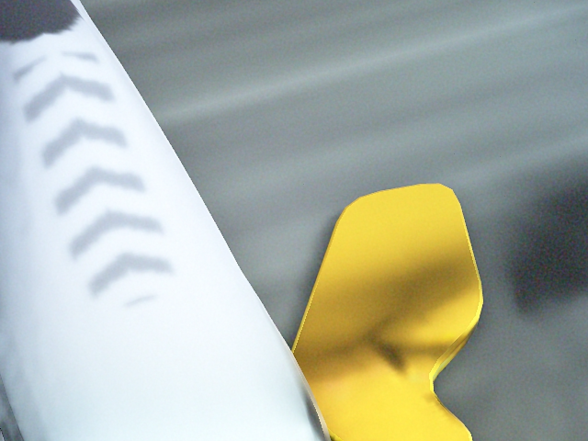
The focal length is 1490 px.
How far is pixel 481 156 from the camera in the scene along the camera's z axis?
60.9 centimetres

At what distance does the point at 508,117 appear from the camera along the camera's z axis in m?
0.626

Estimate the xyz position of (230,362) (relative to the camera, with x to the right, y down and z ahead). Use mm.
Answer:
(-20, 45, 475)

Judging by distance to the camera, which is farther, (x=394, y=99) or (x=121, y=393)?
(x=394, y=99)

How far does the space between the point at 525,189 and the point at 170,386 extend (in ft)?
0.645

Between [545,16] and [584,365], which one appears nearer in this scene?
[584,365]

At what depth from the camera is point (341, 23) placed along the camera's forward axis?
0.661 metres

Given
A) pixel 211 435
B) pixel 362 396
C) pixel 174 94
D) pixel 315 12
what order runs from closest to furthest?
pixel 211 435, pixel 362 396, pixel 174 94, pixel 315 12

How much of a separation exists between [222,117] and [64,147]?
5.36 inches

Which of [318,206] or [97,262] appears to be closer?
[97,262]

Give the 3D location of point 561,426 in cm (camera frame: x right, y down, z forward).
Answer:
(9.3, 7.2, 51.8)

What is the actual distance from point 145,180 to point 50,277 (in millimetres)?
46

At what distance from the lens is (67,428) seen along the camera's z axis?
18.18 inches

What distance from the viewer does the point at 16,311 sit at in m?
0.481

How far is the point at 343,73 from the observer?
0.638 m

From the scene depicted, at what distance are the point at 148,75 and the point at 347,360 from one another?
17.3cm

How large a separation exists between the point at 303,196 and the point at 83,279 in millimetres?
134

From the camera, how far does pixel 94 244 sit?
0.482m

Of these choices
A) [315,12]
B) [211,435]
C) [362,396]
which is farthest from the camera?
[315,12]

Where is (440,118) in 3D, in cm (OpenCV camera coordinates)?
(6.1, -4.3, 62.3)

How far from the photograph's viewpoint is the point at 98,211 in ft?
1.591

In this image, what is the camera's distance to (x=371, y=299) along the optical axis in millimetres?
543

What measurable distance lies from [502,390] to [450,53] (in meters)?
0.182
